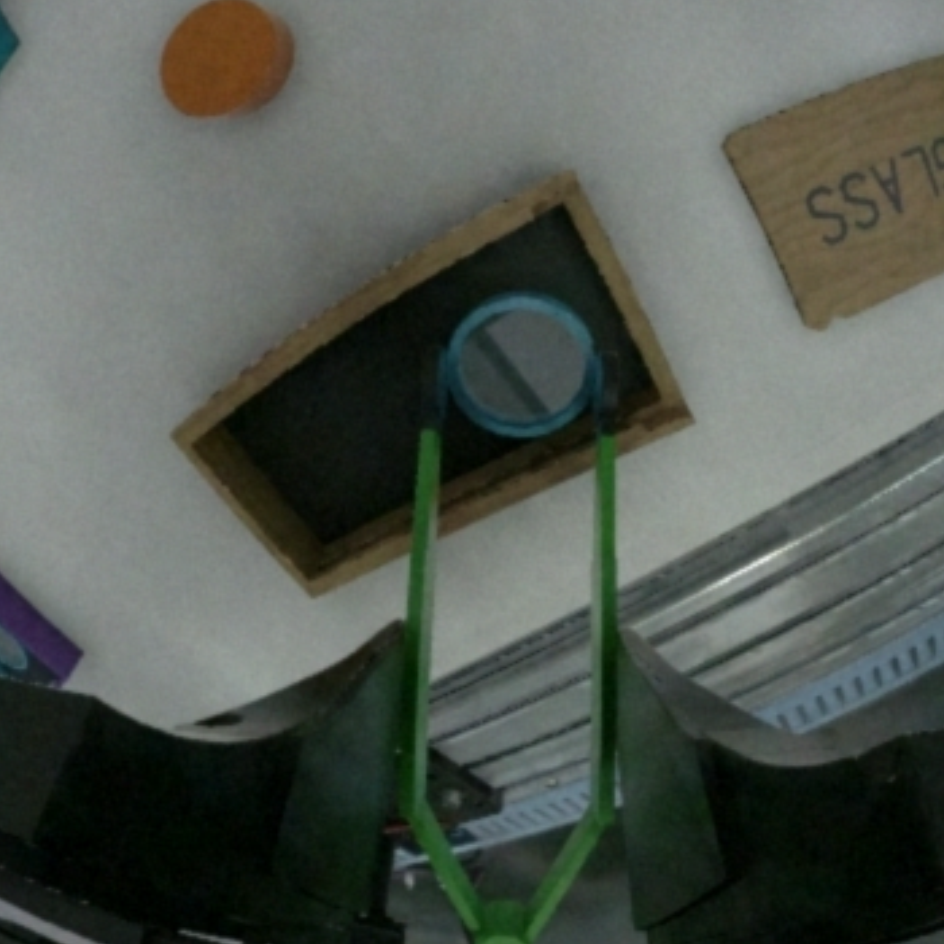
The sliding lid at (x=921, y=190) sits 6.9 in from the gripper's fingertips.
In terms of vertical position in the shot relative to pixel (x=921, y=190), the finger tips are further down.
